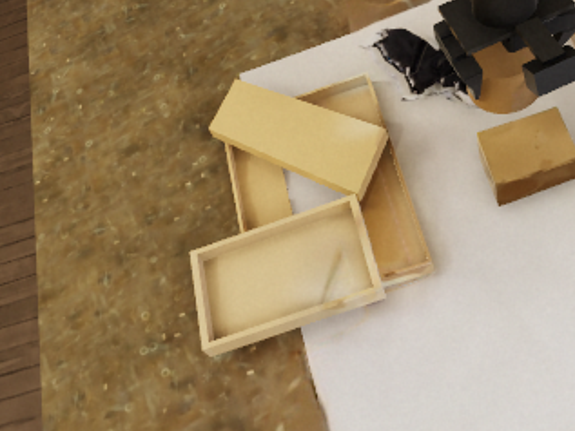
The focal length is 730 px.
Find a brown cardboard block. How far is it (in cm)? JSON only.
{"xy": [514, 154], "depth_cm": 77.6}
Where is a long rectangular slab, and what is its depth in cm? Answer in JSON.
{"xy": [338, 149], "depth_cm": 85.2}
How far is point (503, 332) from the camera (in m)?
0.736
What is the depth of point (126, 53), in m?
1.096
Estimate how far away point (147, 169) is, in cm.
97.1
